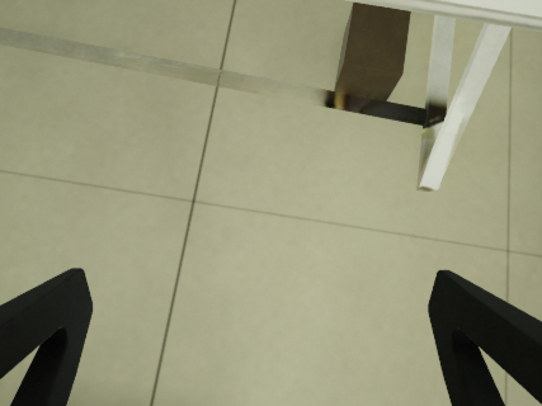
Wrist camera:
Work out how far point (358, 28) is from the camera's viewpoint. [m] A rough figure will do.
1.07

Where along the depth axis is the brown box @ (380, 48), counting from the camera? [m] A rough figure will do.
1.06

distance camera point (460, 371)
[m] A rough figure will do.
0.10

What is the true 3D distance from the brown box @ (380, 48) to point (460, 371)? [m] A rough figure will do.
1.07

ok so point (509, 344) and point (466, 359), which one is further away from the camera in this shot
point (466, 359)

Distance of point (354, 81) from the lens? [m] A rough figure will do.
1.12

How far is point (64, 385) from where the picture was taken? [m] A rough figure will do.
0.10

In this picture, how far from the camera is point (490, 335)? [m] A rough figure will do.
0.09

